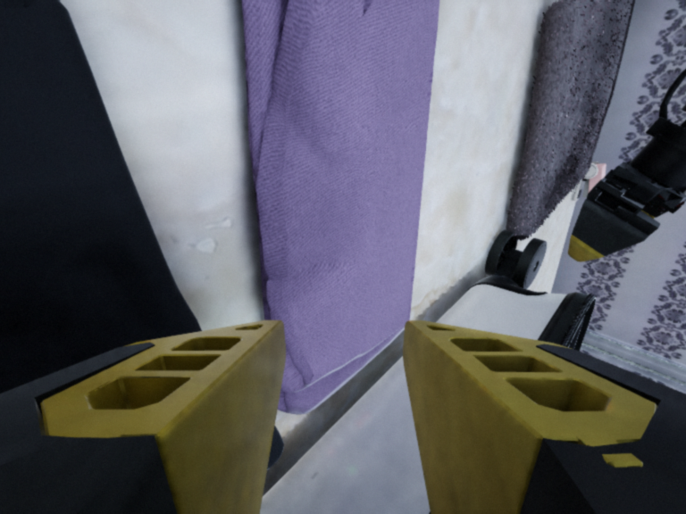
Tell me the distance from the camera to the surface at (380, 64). Around 15.0 centimeters.
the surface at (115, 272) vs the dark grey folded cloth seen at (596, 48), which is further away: The dark grey folded cloth seen at (596, 48).
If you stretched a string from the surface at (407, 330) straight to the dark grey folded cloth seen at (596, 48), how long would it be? Around 40.9 centimeters.
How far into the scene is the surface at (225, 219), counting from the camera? Around 13.7 centimeters.
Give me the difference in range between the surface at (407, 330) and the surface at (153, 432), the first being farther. Around 5.7 centimeters.
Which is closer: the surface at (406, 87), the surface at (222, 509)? The surface at (222, 509).
